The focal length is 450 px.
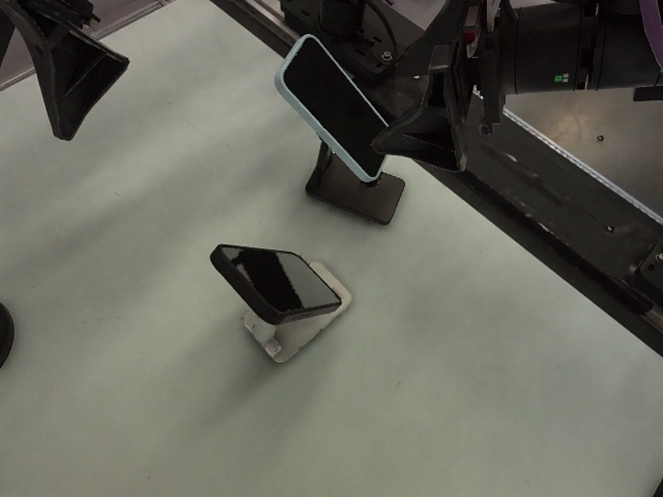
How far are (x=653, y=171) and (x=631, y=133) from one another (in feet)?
0.224

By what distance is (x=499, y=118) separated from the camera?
333 mm

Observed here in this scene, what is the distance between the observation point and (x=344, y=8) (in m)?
0.604

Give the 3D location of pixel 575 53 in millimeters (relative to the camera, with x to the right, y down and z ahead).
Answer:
(154, -123, 283)

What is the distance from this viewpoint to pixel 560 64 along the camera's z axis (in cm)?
29.0

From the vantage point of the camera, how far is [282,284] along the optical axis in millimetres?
364

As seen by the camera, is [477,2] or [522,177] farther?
[522,177]

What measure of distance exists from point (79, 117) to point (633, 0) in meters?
0.382

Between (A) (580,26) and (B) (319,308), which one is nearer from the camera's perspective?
(A) (580,26)

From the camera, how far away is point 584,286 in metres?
0.559

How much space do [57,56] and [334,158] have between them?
0.331m

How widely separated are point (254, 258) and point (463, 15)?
0.751ft

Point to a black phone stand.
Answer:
[358,198]

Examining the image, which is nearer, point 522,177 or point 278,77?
point 278,77

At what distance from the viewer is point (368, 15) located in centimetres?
68.4

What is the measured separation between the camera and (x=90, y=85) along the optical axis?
351mm

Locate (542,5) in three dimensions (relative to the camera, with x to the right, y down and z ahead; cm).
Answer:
(14.0, -16.1, 29.8)

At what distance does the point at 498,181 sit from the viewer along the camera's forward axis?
1.952ft
